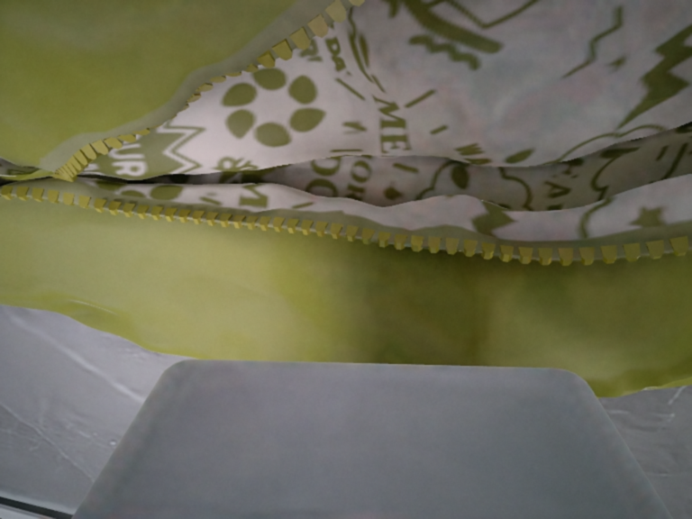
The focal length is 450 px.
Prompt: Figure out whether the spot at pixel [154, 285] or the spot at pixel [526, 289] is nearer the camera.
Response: The spot at pixel [526, 289].

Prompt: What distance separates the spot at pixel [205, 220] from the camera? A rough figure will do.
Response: Approx. 14 cm.

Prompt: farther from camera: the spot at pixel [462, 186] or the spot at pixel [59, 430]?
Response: The spot at pixel [59, 430].

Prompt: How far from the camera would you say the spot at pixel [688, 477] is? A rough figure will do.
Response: Approx. 20 cm.

